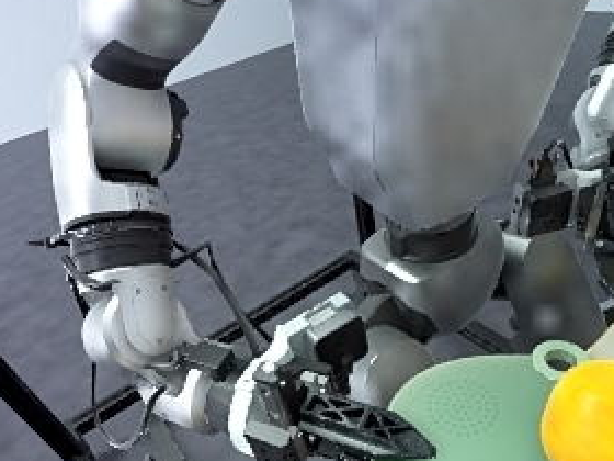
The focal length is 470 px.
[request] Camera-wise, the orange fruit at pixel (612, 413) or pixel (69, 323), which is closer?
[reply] orange fruit at pixel (612, 413)
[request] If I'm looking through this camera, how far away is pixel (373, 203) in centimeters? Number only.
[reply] 39.7
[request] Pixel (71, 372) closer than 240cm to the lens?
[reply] yes
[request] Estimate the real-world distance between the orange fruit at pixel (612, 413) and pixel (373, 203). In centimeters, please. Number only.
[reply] 25.2
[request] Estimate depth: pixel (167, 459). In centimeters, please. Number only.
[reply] 114.5
